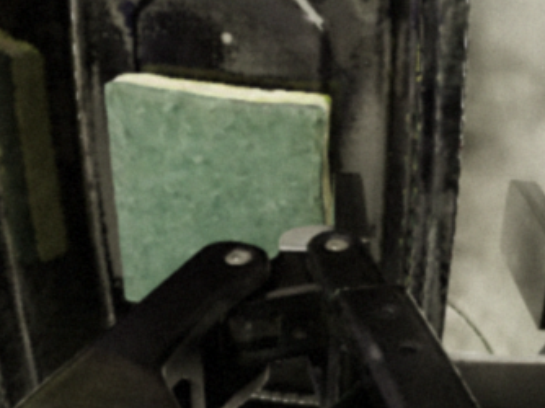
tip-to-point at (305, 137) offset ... 34 millimetres to the left, 12 millimetres up and 25 millimetres forward.
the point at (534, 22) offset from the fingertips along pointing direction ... 33 millimetres.
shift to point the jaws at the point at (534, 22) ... 33 millimetres to the right and 45 millimetres up.
